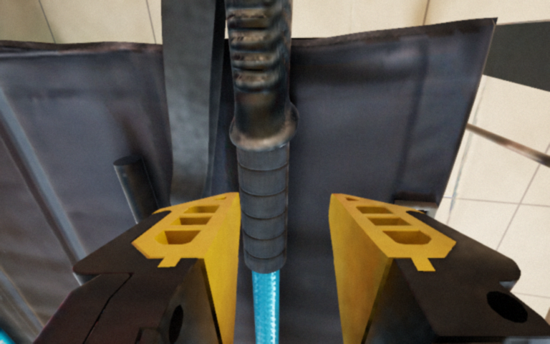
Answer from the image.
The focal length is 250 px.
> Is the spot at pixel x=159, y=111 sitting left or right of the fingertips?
Left
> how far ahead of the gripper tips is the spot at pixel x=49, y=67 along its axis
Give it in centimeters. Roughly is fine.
6 cm
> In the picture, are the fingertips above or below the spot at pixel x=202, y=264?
Above
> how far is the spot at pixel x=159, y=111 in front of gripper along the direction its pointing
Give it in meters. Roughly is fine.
0.04 m
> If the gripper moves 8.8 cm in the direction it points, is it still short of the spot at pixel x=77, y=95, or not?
No
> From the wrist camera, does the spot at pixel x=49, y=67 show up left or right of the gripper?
Left
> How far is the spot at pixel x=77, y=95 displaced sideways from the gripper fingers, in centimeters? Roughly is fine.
12 cm to the left
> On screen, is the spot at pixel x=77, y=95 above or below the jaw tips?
Above
